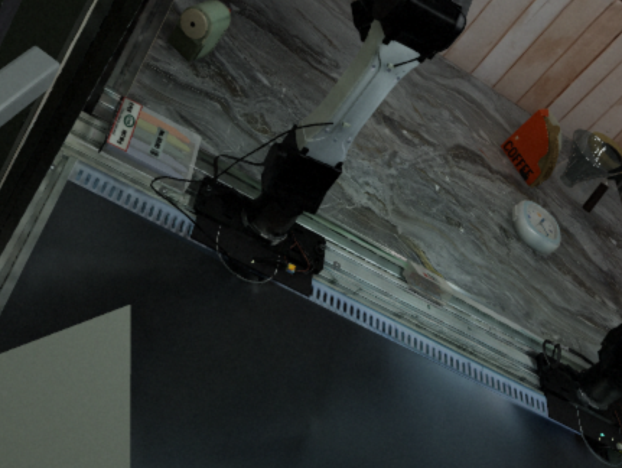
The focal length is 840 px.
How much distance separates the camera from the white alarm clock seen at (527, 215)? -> Roughly 1546 mm.
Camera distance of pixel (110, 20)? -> Roughly 676 mm.
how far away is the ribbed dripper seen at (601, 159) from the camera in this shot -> Roughly 1529 mm.
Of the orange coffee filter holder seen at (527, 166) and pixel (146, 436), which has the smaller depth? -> Pixel (146, 436).
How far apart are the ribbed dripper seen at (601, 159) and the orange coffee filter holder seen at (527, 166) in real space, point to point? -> Roughly 187 mm.
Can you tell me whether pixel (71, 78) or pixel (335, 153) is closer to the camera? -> Pixel (71, 78).
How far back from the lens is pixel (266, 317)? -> Roughly 1079 mm.
